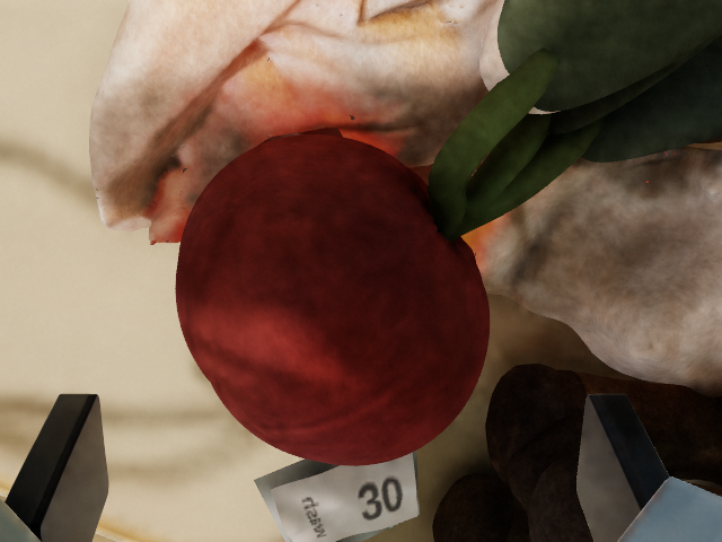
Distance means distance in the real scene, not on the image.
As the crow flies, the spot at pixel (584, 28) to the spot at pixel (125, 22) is 9.7 cm.
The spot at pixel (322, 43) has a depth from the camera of 22.9 cm.
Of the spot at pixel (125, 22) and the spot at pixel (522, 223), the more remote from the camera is the spot at pixel (522, 223).
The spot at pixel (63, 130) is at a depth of 27.8 cm.
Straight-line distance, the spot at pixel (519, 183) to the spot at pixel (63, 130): 13.5 cm.
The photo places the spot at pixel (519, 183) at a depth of 22.2 cm.
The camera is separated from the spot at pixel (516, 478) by 26.9 cm.
